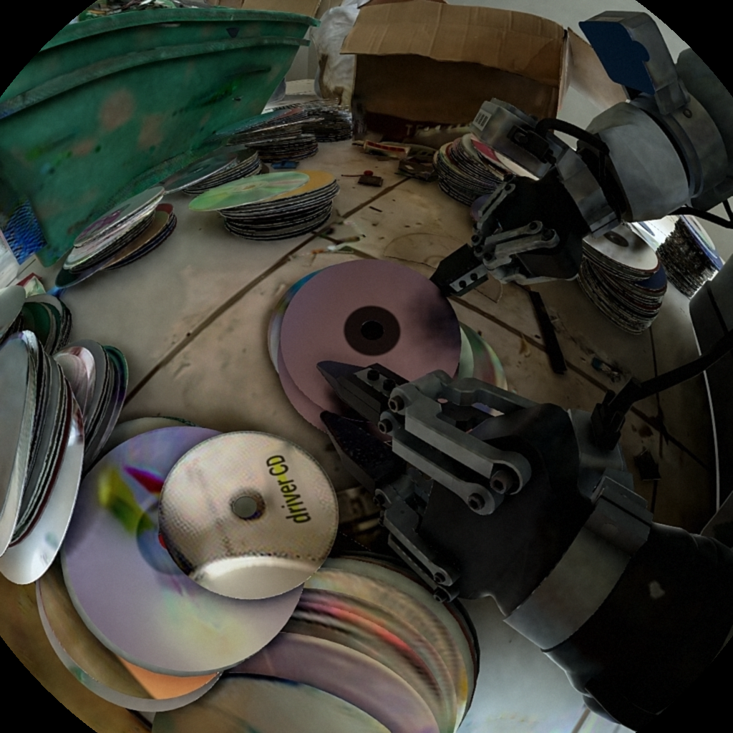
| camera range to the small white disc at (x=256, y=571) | 97 mm |
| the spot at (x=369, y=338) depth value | 206 mm |
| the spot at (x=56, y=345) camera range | 173 mm |
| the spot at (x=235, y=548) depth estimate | 102 mm |
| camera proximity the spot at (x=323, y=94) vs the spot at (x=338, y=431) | The spot at (x=338, y=431) |
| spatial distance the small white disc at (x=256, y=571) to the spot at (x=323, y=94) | 1019 mm |
